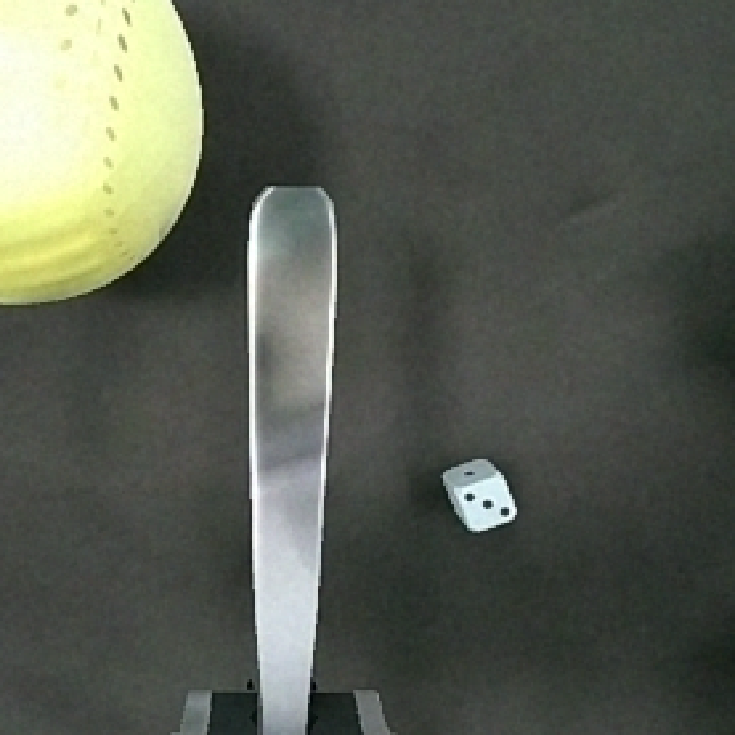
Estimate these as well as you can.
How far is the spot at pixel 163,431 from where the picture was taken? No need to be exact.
16 cm
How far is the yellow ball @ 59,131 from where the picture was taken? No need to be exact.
7 cm
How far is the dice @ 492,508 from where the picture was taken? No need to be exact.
17 cm
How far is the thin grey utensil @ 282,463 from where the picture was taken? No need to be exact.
9 cm
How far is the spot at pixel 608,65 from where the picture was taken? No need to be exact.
16 cm
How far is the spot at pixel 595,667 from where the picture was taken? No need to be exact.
20 cm
